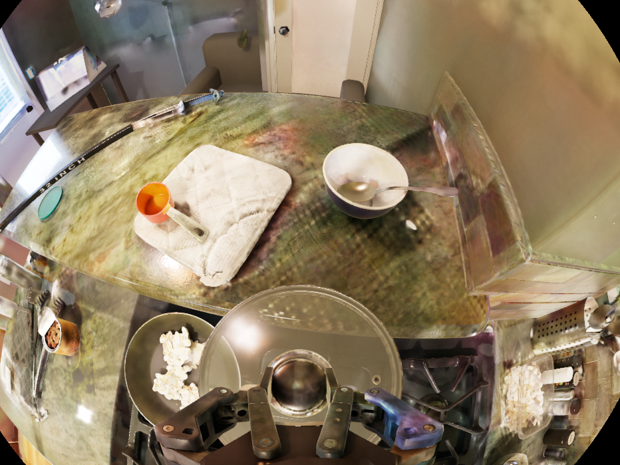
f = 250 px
Looking at the orange cup at [161, 206] and the spot at [267, 146], the camera sits closer to the orange cup at [161, 206].
The estimated depth of the grate at [464, 360] from the camera is 0.366 m.
With the spot at [489, 53] set to zero depth, the spot at [395, 140] sits at 0.194 m.
